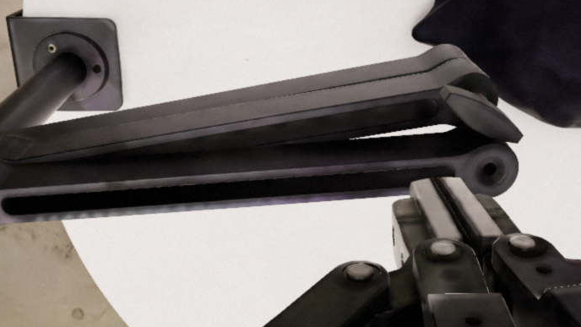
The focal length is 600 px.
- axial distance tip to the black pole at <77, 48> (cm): 31
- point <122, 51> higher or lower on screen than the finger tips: higher
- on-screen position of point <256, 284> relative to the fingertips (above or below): below
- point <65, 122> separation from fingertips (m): 0.22
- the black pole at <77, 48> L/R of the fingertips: left
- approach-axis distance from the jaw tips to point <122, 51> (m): 0.32
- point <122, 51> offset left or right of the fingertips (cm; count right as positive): -17
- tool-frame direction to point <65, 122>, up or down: down
